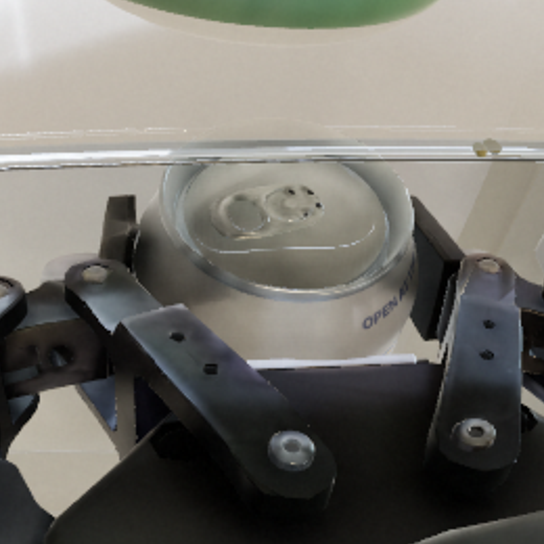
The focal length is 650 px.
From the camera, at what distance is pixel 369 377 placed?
10.1 centimetres

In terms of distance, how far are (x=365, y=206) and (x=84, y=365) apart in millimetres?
69

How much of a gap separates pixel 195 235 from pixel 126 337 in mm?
42

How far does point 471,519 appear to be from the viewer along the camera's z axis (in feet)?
0.253

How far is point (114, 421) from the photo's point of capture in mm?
114

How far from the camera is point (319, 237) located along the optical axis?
134 mm

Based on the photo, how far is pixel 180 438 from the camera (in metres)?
0.087

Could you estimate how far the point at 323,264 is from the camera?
0.130 m

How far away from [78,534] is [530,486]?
0.059m

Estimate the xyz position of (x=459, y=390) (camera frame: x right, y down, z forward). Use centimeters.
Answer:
(2.7, 1.7, 9.0)

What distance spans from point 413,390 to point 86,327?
2.29 inches

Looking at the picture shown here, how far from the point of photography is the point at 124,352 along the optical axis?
9.7 cm

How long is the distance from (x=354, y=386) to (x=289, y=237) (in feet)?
0.141

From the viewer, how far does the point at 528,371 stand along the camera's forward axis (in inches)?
5.29

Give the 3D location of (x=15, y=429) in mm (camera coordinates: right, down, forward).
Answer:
(-46, 30, 111)

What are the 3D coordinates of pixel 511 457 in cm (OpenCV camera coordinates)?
(3.1, 2.4, 7.8)

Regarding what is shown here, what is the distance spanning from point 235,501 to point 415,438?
28 mm

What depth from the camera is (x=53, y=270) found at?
0.432 feet
